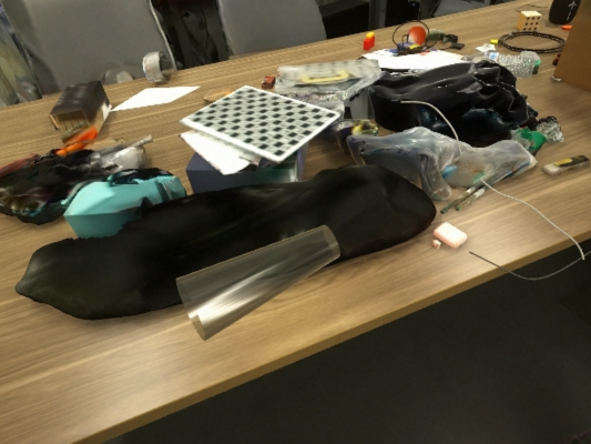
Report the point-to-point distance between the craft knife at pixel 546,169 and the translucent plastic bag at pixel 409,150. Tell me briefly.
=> Straight line: 0.306 m.
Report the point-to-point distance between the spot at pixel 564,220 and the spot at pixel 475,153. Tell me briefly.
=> Straight line: 0.205 m.
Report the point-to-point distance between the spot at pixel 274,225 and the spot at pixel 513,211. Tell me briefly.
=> Straight line: 0.464 m.
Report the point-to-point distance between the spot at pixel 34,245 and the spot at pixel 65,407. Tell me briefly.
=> Straight line: 0.378 m.
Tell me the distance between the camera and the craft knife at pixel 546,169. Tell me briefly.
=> 0.782 m or so.
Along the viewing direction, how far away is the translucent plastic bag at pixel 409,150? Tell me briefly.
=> Maybe 0.746 m.
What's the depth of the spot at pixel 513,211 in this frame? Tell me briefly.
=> Somewhere near 0.713 m.
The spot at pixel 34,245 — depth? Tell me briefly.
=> Approximately 0.759 m.
